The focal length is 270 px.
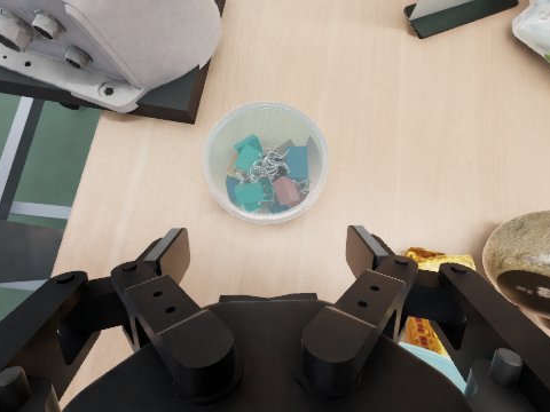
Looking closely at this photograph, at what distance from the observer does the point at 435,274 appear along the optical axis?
0.337ft

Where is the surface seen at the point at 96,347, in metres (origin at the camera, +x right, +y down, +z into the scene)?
(-0.148, 0.118, 0.229)

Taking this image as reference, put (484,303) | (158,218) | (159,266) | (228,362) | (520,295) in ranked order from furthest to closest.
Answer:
(158,218) > (520,295) > (159,266) > (484,303) > (228,362)

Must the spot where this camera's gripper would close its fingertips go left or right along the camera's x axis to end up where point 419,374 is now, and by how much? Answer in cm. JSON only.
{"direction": "right", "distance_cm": 3.5}

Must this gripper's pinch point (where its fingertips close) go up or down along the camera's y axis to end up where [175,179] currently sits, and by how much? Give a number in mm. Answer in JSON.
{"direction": "up", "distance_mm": 44}

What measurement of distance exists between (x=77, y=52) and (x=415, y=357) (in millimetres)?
292

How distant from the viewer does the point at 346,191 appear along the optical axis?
0.849 ft

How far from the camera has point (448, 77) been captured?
0.29 metres

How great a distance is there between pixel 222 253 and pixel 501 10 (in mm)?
408

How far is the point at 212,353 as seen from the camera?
54 millimetres

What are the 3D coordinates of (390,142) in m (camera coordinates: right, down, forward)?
(0.116, -0.064, 0.270)

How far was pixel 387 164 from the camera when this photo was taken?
0.27 metres

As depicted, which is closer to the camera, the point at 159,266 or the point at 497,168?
the point at 159,266

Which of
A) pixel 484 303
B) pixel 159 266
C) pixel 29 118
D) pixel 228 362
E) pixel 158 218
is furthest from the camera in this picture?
pixel 29 118

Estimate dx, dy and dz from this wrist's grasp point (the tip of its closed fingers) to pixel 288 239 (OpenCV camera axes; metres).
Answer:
(0.016, 0.013, 0.097)

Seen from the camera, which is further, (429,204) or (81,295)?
(429,204)

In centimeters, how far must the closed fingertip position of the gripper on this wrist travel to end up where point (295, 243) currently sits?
10.0

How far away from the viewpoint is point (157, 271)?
0.11 metres

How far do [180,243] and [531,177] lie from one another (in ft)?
1.09

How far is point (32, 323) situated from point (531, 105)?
41.7 cm

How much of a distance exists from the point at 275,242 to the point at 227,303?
0.17m

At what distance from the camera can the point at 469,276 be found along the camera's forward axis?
0.301 ft

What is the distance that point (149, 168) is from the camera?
26.2cm

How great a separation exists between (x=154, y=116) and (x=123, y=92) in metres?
0.03

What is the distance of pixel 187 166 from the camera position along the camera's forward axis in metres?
0.26

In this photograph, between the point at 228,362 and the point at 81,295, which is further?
the point at 81,295

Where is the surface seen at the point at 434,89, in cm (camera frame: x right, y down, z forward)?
(17.0, -12.3, 28.2)
